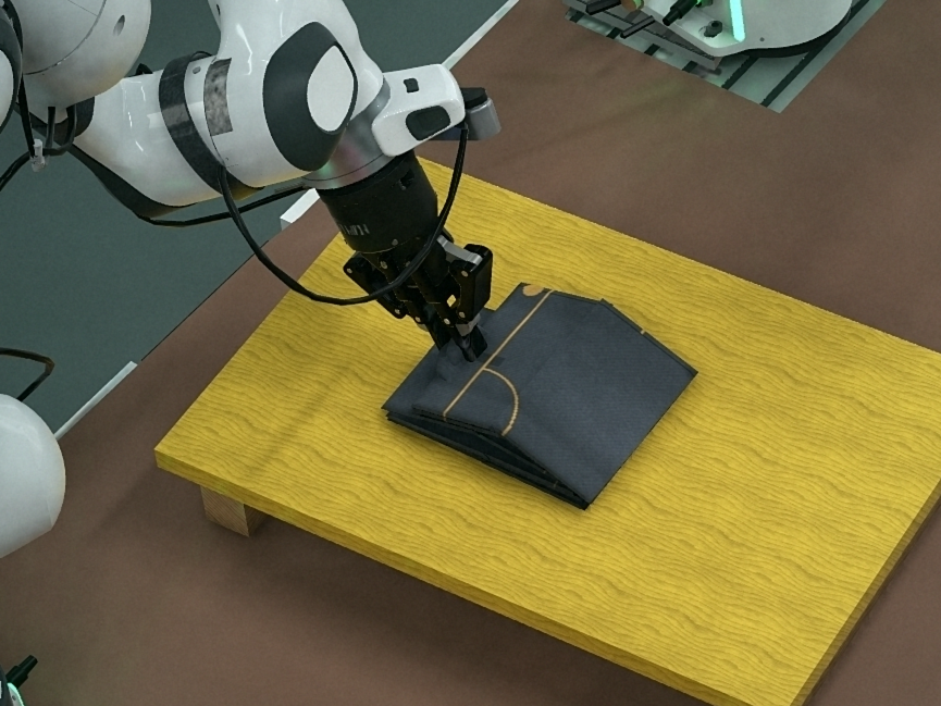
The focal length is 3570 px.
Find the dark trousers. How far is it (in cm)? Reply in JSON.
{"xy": [585, 383], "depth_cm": 265.4}
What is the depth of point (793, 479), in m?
2.629
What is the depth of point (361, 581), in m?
2.705
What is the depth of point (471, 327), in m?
2.657
